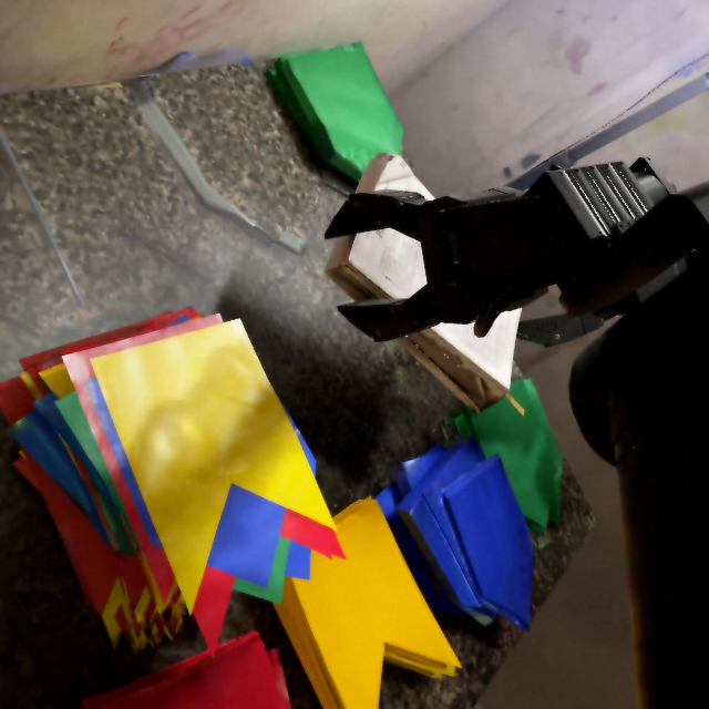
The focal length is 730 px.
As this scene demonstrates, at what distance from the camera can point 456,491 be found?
743 millimetres

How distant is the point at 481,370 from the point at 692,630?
1.288 feet

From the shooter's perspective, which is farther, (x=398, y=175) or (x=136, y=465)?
(x=398, y=175)

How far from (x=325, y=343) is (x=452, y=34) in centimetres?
63.8

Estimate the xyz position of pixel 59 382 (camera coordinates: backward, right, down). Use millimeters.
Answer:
(-475, -193, 18)

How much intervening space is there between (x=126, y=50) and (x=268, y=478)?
412mm

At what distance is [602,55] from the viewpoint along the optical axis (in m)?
1.06

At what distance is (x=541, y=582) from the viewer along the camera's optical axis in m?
0.89

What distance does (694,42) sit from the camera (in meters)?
0.98

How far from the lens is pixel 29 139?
618mm

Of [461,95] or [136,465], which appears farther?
[461,95]

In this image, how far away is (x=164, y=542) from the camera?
466 millimetres

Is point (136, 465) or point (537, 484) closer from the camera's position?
point (136, 465)

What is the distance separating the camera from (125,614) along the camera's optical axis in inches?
20.08

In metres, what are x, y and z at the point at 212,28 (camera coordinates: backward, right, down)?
(-0.700, -0.137, -0.314)

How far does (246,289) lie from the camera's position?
72.4cm

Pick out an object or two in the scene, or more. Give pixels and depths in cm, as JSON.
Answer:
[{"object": "ring lamp stand", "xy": [648, 112], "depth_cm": 91.8}]

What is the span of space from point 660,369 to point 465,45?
39.50 inches
